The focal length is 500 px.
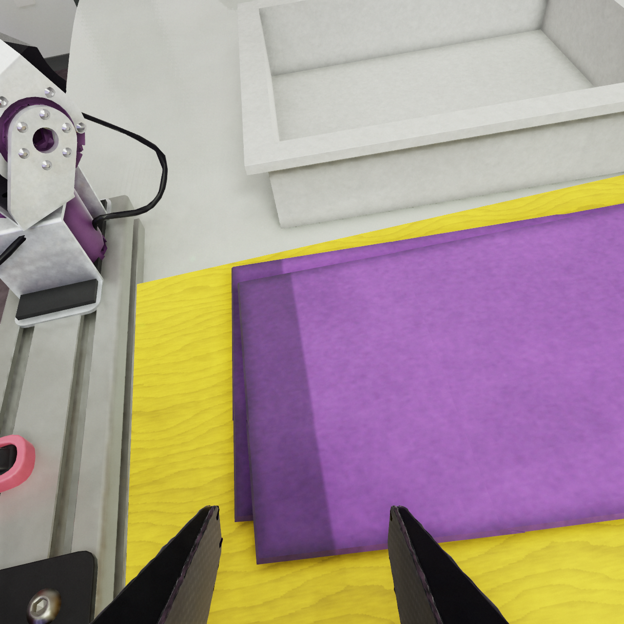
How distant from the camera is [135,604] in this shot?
0.240 ft

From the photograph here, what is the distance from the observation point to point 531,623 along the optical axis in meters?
0.14

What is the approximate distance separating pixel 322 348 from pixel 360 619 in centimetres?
9.2

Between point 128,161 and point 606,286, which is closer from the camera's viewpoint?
point 606,286

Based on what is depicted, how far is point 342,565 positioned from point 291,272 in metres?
0.12

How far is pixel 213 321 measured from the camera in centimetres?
22.4

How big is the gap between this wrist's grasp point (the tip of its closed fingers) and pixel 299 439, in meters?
0.07

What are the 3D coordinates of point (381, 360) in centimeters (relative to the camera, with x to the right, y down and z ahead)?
(2.7, 1.9, 19.0)

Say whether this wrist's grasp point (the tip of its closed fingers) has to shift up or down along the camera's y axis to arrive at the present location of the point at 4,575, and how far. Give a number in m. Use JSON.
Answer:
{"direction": "down", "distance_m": 0.075}

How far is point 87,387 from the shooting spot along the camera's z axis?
0.988ft

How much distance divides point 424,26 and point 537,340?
0.47m

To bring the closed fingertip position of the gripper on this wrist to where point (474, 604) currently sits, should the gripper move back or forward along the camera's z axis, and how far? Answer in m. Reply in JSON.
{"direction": "back", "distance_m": 0.031}

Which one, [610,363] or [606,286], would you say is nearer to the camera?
[610,363]

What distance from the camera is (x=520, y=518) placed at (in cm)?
15.1

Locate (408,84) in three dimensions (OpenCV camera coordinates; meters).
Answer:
(0.100, -0.234, 0.513)

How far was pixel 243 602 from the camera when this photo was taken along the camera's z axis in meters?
0.15

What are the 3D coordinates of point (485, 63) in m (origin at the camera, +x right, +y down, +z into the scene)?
(0.181, -0.259, 0.521)

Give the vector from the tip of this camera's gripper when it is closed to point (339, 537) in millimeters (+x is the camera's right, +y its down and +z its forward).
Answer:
(9, 26, 49)

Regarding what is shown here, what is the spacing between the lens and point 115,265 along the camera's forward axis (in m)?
0.35

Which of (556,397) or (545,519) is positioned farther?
(556,397)

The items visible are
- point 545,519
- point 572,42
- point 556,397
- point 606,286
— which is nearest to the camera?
point 545,519

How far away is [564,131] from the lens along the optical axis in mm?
365

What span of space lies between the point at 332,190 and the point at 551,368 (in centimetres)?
24.3

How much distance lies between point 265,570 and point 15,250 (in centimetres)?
25.3

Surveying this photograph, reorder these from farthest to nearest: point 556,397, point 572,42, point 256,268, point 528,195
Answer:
1. point 572,42
2. point 528,195
3. point 256,268
4. point 556,397

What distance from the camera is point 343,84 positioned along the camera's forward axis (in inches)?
20.82

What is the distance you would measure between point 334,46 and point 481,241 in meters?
0.41
